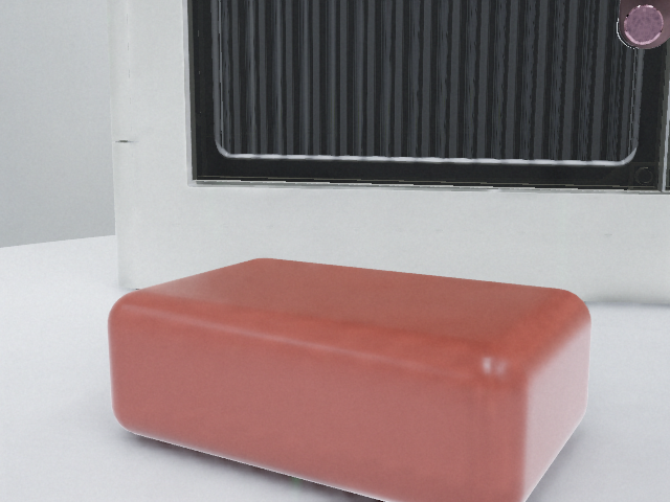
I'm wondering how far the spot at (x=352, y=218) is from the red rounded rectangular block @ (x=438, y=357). 192 millimetres
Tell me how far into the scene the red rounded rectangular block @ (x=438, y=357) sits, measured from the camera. 138 millimetres
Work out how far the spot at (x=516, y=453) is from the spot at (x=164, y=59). 247 millimetres
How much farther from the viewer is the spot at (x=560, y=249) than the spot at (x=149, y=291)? 137 millimetres
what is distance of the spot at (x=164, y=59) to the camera 327 millimetres
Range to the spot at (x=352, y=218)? 327 millimetres
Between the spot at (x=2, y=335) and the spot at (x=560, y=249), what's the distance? 216 millimetres
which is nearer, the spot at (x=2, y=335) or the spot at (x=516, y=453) the spot at (x=516, y=453)
